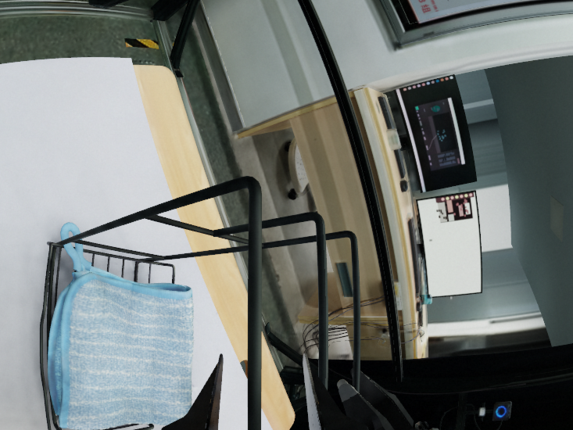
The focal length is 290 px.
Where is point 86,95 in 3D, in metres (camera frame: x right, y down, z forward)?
(-0.238, -0.147, 0.268)

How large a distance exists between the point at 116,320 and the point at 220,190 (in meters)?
0.209

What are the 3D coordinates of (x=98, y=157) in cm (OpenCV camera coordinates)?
(-21.6, -6.8, 28.1)

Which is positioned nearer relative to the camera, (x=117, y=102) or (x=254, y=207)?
(x=254, y=207)

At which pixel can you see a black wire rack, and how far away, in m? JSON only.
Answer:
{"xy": [254, 288], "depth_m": 0.086}

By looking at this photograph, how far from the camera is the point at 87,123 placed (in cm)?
26.9

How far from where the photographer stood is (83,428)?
0.163 meters

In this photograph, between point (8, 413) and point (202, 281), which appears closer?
point (8, 413)

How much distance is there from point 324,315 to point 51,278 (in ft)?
0.860

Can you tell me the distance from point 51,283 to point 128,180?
0.156 metres

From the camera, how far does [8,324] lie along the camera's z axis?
6.44 inches

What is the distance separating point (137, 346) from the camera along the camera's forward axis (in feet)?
0.777

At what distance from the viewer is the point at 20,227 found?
0.634 feet

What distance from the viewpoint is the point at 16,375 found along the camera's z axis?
156mm

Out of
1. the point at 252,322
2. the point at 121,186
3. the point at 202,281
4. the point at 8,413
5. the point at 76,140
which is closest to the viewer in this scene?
the point at 252,322

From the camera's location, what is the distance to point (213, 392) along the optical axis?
0.069m

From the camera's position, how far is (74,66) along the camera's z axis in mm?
252

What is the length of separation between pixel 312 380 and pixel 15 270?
28.3 cm
